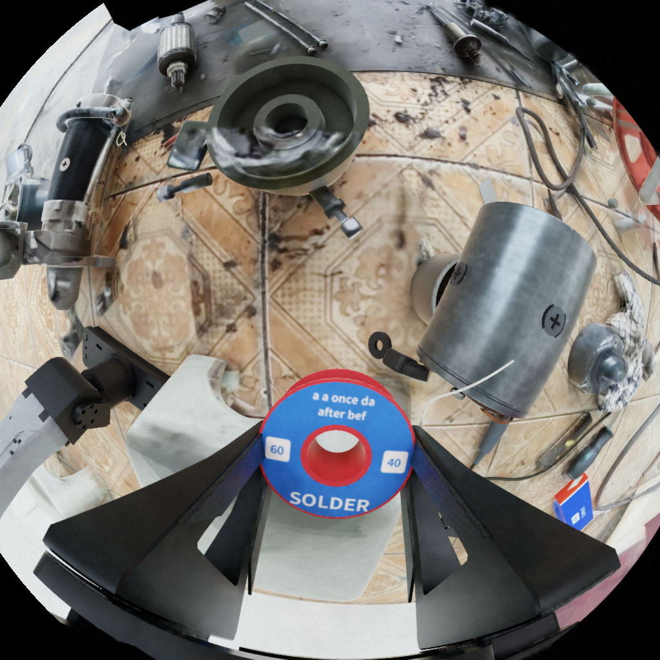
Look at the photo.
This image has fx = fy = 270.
The distance separating the armature near x=178, y=58 and the grey motor housing near x=539, y=257 is roughly 43 cm.
Of the armature near x=178, y=58 and the grey motor housing near x=539, y=257, the camera is farther from the armature.
The dark green housing near x=276, y=133 sits deeper in the scene than pixel x=361, y=422, by 12 cm.
The distance from the camera to pixel x=405, y=57 comes out to 20 cm.
In this image, the depth of the dark grey end cap near x=591, y=367 is roughly 23 cm.
Pixel x=319, y=58 sits 15 cm from the camera.
